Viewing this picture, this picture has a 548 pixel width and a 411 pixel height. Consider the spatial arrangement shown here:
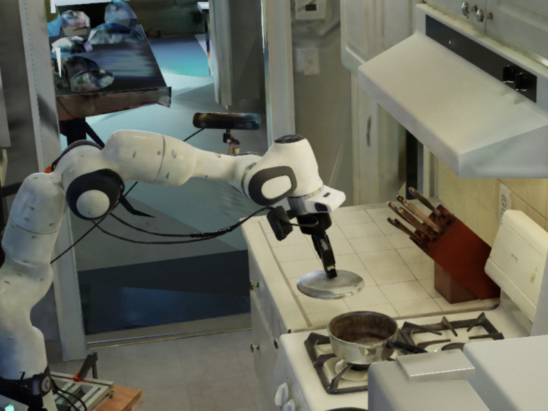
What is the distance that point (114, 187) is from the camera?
2.289m

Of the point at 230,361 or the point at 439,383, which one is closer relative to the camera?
the point at 439,383

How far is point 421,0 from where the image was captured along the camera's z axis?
2437 millimetres

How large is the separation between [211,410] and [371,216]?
116.8 centimetres

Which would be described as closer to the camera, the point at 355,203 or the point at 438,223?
the point at 438,223

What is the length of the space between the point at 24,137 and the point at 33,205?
1.897 metres

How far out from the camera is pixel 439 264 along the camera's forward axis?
268.1cm

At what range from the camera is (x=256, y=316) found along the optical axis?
3.324 meters

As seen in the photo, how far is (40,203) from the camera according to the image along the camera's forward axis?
7.586 feet

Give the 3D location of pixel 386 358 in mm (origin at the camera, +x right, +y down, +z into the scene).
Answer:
(249, 339, 2438)

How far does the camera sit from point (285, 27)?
13.610ft

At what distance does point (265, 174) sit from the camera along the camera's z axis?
2.426 m

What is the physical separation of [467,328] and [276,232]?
55.2 centimetres

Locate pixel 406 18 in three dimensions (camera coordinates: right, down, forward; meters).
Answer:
(0.307, -0.431, 2.542)

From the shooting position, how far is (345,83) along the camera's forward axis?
4310mm

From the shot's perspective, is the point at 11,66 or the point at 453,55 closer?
the point at 453,55

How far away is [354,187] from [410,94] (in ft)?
7.577

